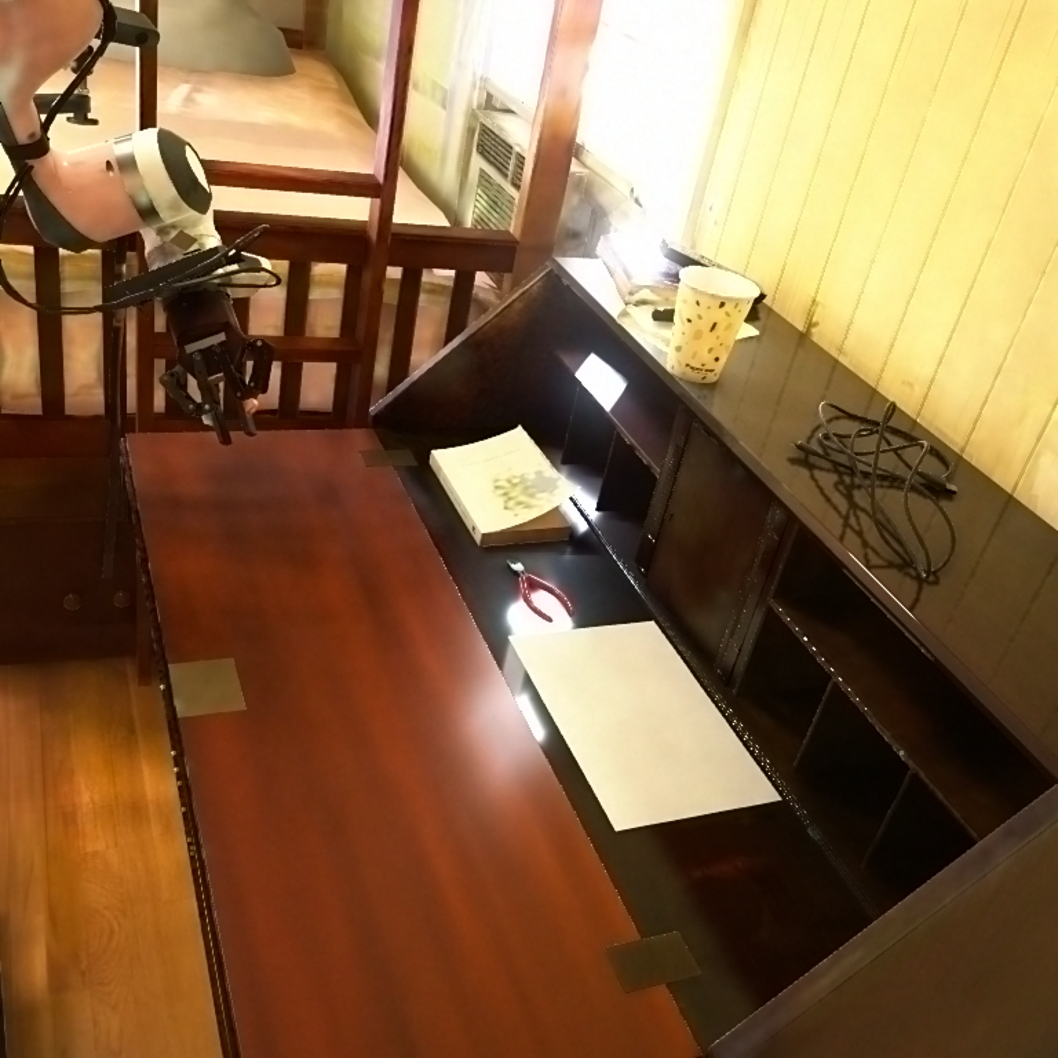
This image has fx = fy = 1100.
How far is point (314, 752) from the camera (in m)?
1.011
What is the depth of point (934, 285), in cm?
127.2
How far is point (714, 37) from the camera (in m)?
1.610
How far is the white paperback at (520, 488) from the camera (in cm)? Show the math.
Real size ≈ 14.2 cm
Edge pixels: (456, 507), (563, 477)
Apparent size = √((563 − 456)² + (507 − 477)²) = 111 px
Distance from the camera = focal length × real size ÷ apparent size = 1100 × 14.2 ÷ 111 = 140.7 cm
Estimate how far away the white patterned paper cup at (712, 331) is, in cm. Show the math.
Real size ≈ 13.0 cm
Edge pixels: (705, 382), (721, 270)
Apparent size = √((721 − 705)² + (382 − 270)²) = 113 px
Distance from the camera = focal length × real size ÷ apparent size = 1100 × 13.0 ÷ 113 = 126.5 cm
